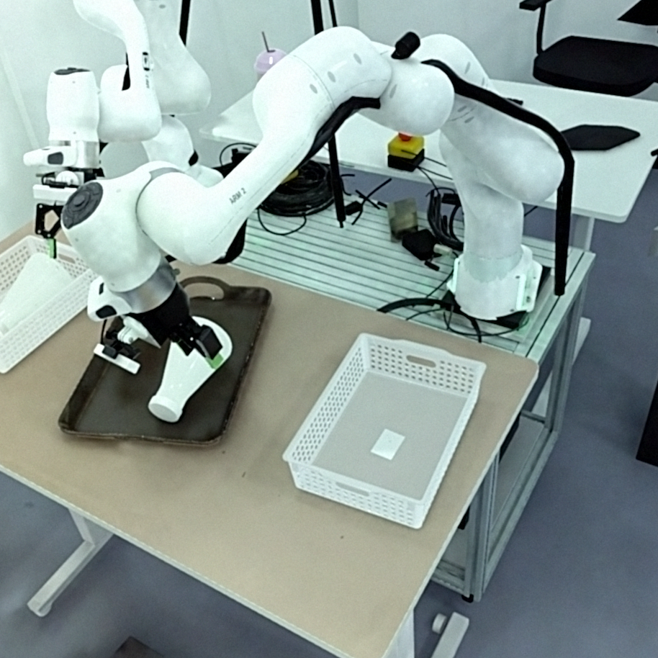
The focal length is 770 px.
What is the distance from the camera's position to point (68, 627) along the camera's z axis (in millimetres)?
1980

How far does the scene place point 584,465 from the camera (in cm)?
225.1

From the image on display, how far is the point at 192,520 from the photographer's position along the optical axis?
3.665 feet

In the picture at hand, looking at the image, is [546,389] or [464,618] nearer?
[464,618]

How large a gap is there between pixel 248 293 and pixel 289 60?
537mm

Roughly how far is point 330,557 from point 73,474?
0.433m

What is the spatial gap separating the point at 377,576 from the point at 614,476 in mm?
1404

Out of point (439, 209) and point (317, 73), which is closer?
point (317, 73)

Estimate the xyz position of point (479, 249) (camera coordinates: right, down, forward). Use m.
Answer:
(0.289, -0.154, 1.493)

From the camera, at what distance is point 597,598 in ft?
6.372

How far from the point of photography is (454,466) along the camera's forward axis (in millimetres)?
1157

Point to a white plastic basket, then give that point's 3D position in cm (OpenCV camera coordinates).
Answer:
(392, 422), at (10.1, 14.8, 122.7)

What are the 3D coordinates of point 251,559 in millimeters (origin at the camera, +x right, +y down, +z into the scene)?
(-107, 317, 1061)

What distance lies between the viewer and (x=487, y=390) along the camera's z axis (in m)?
1.268

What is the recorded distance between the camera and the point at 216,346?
3.743ft

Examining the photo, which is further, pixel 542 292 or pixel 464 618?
pixel 464 618

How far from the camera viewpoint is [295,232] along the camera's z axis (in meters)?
1.920

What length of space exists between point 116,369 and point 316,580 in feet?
1.829
